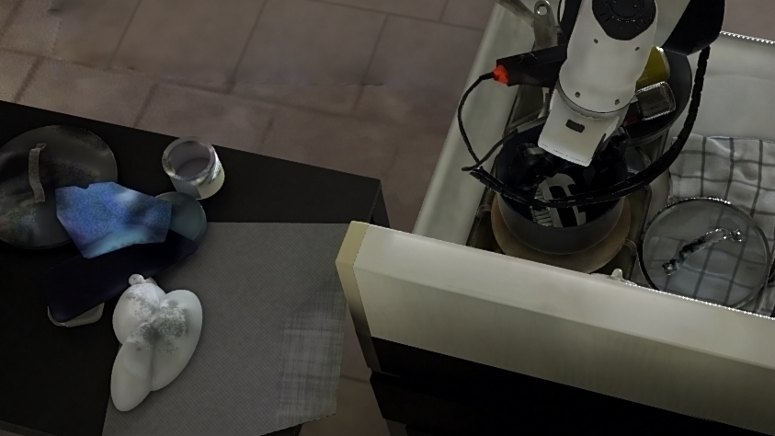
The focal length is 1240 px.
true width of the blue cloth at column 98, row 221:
0.5 feet.
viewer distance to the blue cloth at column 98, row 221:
6.2 feet.
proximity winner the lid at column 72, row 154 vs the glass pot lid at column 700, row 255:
The glass pot lid.
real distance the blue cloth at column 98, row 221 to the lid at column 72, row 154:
0.4 feet.
